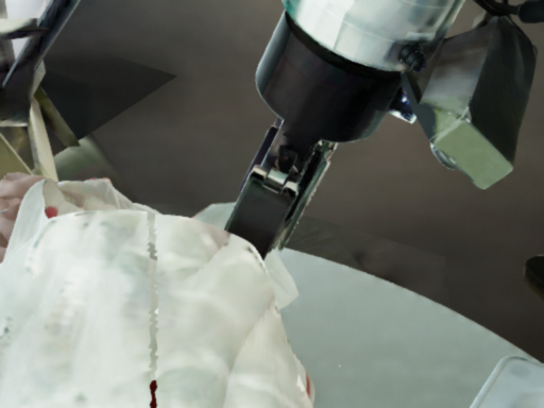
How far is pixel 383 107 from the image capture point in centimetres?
60.6

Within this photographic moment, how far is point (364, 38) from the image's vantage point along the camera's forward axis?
0.560 metres

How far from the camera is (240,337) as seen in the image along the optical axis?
1.915 ft

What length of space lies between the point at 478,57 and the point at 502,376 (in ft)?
0.659

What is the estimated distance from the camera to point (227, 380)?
1.930ft

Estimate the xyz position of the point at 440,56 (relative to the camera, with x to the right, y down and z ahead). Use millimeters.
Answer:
(91, -80, 621)

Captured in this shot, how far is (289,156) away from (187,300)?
0.096 meters

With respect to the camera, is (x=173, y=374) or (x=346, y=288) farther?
(x=346, y=288)

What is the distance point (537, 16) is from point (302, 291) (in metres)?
0.474

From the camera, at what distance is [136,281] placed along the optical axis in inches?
23.43

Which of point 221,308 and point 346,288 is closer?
point 221,308

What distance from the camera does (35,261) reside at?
0.612m

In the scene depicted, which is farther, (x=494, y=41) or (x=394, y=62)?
(x=494, y=41)

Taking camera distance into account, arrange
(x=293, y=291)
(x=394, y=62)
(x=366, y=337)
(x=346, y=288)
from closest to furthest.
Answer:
(x=394, y=62) < (x=293, y=291) < (x=366, y=337) < (x=346, y=288)

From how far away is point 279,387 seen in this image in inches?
23.25

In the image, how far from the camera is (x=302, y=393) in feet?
1.964

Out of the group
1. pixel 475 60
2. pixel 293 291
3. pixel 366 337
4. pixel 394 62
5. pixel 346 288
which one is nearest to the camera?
pixel 394 62

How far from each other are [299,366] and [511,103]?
0.305 meters

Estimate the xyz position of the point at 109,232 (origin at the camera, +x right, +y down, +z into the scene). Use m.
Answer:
(-0.086, 0.015, 0.604)

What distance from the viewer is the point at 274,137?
63.5 centimetres

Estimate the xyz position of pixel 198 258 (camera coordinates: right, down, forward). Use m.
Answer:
(-0.038, 0.028, 0.590)

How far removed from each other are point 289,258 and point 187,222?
0.507 m

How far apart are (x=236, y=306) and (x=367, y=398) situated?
0.365 meters
